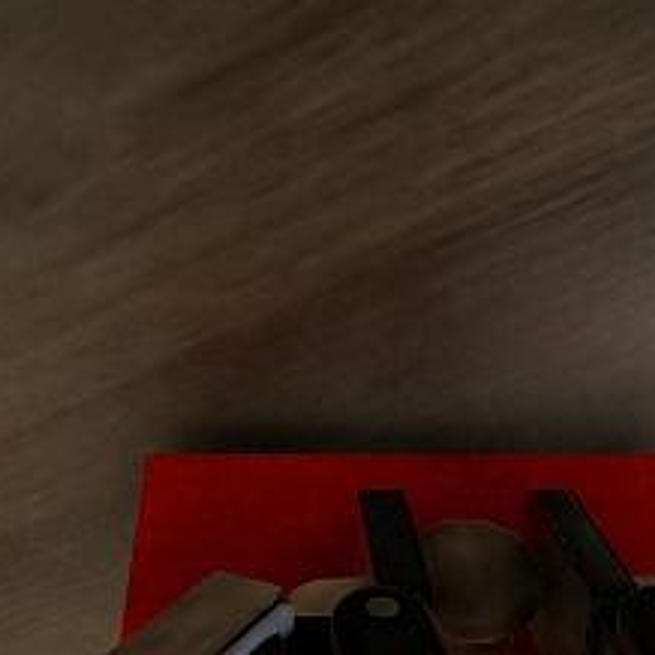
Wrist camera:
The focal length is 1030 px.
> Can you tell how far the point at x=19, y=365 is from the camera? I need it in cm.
20.5 cm
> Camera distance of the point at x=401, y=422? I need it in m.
0.217 m
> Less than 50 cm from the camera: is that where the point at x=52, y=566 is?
Yes
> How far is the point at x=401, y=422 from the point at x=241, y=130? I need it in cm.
7.2 cm
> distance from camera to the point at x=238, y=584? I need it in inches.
4.6 in
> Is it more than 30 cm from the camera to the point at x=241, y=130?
No
